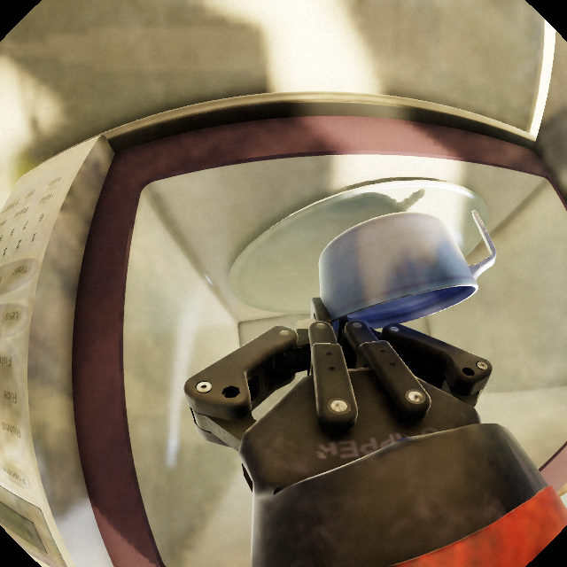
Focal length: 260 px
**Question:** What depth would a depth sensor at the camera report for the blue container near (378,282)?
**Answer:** 117 mm

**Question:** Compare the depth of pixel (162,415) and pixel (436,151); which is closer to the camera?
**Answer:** pixel (162,415)

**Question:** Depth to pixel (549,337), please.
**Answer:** 170 mm

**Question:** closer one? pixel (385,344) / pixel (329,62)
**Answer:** pixel (385,344)

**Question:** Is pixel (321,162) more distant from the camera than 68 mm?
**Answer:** yes

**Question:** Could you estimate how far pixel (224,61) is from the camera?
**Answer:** 115 mm

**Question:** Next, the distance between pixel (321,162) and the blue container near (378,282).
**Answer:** 78 mm

